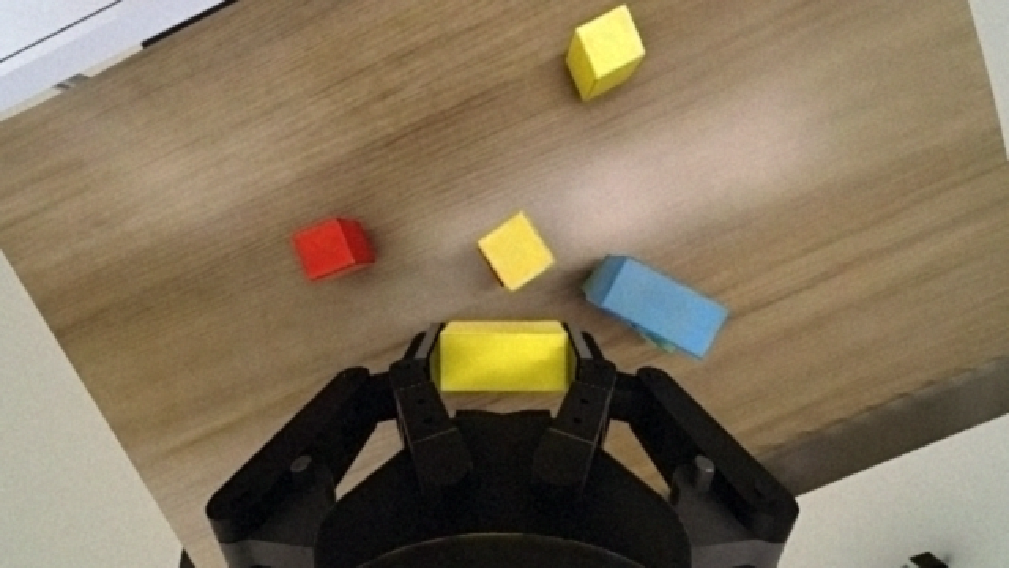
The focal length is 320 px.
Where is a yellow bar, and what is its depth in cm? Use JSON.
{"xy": [492, 357], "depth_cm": 15.4}
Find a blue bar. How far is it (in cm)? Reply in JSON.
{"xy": [647, 289], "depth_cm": 16.0}
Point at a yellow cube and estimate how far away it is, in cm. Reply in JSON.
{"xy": [519, 250], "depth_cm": 15.9}
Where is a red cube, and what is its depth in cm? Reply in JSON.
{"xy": [336, 259], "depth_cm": 18.7}
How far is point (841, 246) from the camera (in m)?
0.216
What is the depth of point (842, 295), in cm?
22.0
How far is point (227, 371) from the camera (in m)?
0.226
